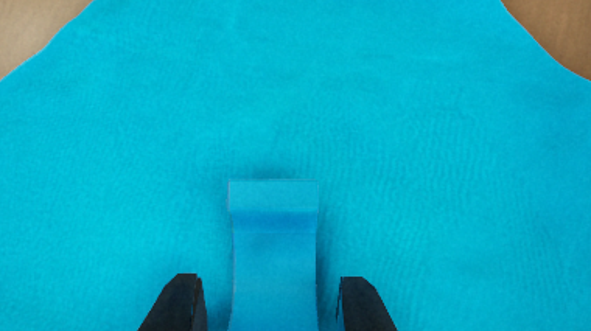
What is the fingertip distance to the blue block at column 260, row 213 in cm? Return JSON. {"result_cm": 3.1}
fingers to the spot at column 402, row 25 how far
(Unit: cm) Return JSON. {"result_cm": 12.5}
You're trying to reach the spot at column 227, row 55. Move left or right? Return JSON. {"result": "left"}
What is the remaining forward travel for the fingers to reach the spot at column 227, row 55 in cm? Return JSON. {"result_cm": 7.3}
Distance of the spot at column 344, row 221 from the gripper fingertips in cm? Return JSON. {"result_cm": 4.2}
